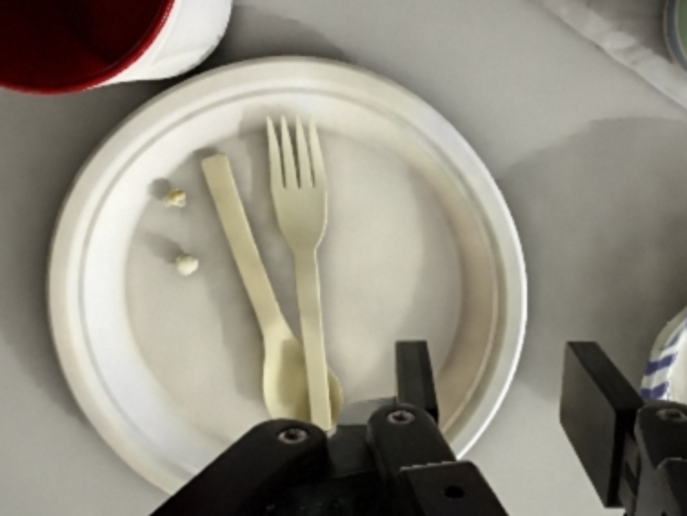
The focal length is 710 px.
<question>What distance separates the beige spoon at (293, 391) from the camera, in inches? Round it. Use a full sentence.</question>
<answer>The beige spoon at (293, 391) has a depth from the camera of 14 in.</answer>
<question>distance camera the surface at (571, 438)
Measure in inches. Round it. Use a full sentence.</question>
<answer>The z-distance from the camera to the surface at (571, 438) is 6 in.</answer>
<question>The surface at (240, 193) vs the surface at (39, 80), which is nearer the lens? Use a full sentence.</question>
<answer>Of the surface at (39, 80) and the surface at (240, 193), the one nearer the lens is the surface at (39, 80).</answer>
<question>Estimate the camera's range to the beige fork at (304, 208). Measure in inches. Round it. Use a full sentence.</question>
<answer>Relative to the camera, the beige fork at (304, 208) sits at a depth of 13 in.</answer>
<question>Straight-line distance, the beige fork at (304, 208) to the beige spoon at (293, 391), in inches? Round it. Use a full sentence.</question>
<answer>The distance separating the beige fork at (304, 208) and the beige spoon at (293, 391) is roughly 4 in.</answer>
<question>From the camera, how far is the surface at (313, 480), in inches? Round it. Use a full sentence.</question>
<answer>The z-distance from the camera to the surface at (313, 480) is 5 in.</answer>
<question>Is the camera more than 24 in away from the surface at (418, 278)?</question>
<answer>No</answer>
